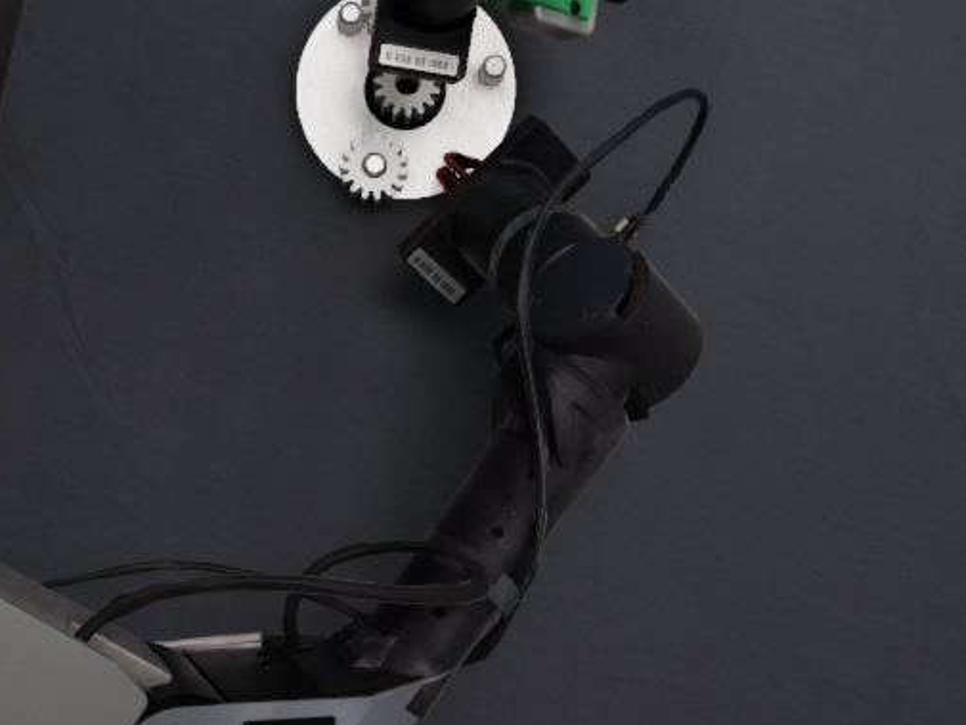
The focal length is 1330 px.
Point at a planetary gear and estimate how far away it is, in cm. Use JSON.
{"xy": [421, 96], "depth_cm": 81.4}
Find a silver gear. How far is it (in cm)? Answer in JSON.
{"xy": [391, 173], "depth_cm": 80.8}
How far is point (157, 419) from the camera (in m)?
0.853
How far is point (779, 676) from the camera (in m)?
0.834
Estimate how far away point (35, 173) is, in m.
0.854
